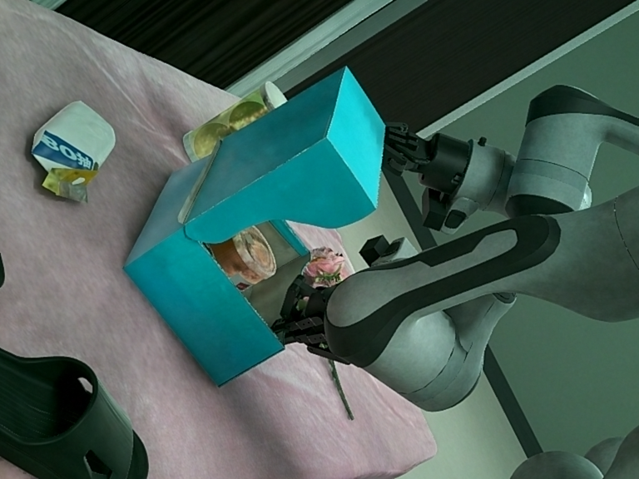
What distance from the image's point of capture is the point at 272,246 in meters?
1.59

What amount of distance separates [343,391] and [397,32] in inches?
50.10

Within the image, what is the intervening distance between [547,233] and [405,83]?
1.95 m

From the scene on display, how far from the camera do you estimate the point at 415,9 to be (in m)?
2.69

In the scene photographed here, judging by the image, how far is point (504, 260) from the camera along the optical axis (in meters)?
1.02

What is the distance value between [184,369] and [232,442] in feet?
0.34

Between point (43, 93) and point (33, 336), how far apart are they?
15.49 inches

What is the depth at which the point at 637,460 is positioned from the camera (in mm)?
908

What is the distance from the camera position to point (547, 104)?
1.44 m

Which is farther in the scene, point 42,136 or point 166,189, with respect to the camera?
point 166,189

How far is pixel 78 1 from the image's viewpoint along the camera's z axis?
1996mm

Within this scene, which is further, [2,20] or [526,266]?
[2,20]

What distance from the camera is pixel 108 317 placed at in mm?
1238

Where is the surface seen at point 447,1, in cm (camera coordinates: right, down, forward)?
(30.5, -56.9, 269.9)

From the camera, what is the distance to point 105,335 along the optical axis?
1.21 m

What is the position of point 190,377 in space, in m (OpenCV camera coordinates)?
(-0.151, 0.162, 1.332)

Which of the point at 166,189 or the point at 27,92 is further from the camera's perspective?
the point at 166,189
